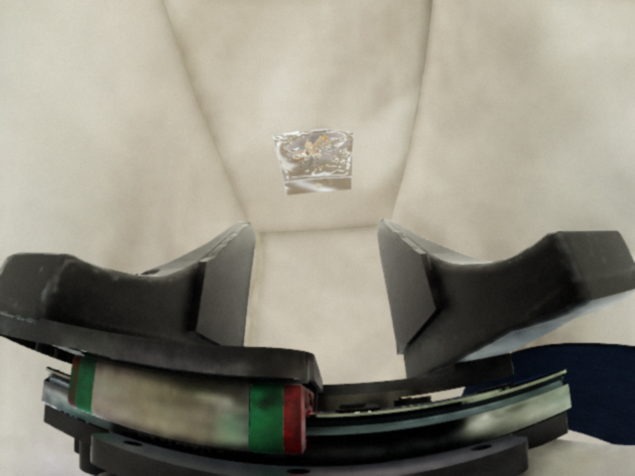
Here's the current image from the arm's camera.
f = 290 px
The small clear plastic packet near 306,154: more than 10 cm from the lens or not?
yep
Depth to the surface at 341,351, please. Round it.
22 cm or so.
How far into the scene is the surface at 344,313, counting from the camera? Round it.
Roughly 25 cm from the viewpoint.
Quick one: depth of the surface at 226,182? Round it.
23 cm, roughly.
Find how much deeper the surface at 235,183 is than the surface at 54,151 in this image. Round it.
16 cm, approximately.
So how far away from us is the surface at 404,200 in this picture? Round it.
Depth: 21 cm.
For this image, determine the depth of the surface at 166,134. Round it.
I'd estimate 15 cm.
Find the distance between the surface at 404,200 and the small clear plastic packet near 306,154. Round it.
They're about 8 cm apart.
